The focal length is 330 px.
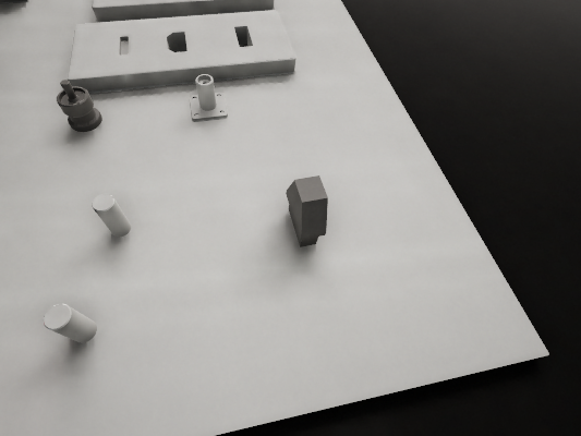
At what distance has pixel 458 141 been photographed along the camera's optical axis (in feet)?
0.590

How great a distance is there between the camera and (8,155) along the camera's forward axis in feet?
0.464

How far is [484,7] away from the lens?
25.5cm

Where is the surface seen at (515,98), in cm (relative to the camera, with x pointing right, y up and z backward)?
(12.9, 6.9, -20.2)

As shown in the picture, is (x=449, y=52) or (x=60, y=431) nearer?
(x=60, y=431)

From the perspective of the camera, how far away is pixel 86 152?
14.6cm

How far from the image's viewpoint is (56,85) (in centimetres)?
16.7

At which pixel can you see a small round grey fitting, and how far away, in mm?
(82, 113), 145 mm

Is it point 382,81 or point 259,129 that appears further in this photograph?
point 382,81

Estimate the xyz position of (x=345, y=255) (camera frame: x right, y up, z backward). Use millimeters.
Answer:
(21, -15, -132)

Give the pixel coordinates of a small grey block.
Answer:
(310, 198)

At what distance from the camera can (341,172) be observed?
0.154 meters

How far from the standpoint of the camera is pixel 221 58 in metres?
0.175

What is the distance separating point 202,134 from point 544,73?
21.3 centimetres

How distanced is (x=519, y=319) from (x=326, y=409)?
0.076 metres

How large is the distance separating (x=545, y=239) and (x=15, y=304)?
21.1 centimetres

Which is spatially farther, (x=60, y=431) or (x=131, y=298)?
(x=131, y=298)

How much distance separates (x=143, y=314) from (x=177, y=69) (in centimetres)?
12.3

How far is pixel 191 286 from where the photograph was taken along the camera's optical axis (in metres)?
0.120
